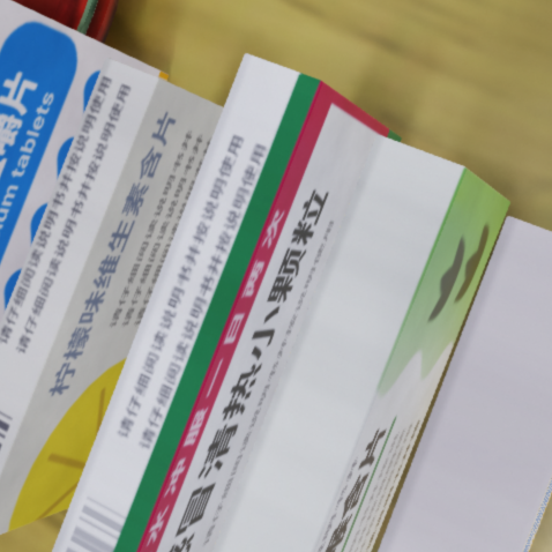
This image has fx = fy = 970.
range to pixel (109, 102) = 20.7 cm
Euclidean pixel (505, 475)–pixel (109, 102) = 11.2 cm
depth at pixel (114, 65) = 20.7 cm
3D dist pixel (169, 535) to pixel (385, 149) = 9.0 cm
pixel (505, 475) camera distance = 15.5 cm
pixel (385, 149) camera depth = 17.7 cm
